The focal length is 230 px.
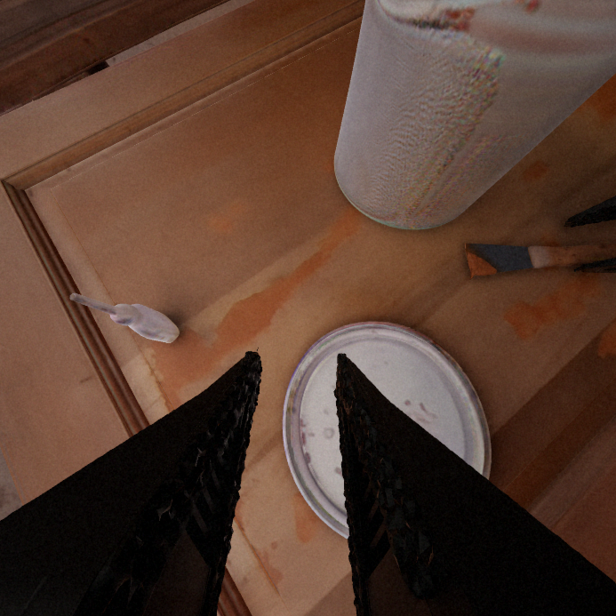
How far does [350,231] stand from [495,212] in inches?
6.74

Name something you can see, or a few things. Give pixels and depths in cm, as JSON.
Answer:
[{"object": "small white glue bottle", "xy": [156, 322], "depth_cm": 18.9}, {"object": "putty knife", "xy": [502, 259], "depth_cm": 26.0}]

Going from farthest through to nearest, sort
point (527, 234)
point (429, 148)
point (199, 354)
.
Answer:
1. point (527, 234)
2. point (199, 354)
3. point (429, 148)

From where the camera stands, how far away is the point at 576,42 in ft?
0.39

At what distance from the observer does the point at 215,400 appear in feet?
0.20

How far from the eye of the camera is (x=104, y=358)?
8.54 inches

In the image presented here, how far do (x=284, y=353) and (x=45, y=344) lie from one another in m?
0.23

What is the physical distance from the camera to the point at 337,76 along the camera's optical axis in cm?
32.5

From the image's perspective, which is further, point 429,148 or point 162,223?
point 162,223

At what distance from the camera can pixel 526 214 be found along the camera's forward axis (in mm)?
282

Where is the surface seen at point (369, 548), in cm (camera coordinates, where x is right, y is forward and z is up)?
(1.6, 6.4, -6.6)

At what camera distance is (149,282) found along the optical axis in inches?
9.34

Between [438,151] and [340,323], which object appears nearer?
[438,151]

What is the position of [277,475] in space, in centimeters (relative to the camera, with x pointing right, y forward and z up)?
(-2.8, 20.0, -14.7)

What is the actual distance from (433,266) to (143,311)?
288mm

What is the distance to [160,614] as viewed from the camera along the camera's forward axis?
0.123ft

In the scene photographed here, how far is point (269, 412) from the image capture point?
0.696ft

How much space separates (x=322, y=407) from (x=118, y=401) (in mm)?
191
